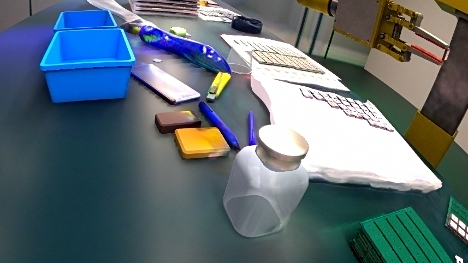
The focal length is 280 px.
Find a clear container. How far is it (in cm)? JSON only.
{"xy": [248, 197], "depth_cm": 25.4}
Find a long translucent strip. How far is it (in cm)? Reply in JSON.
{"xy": [124, 15], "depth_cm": 108.4}
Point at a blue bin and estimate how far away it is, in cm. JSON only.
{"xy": [71, 56], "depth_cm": 59.9}
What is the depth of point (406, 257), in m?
0.236
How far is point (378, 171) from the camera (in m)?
0.365
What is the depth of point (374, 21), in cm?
36.7
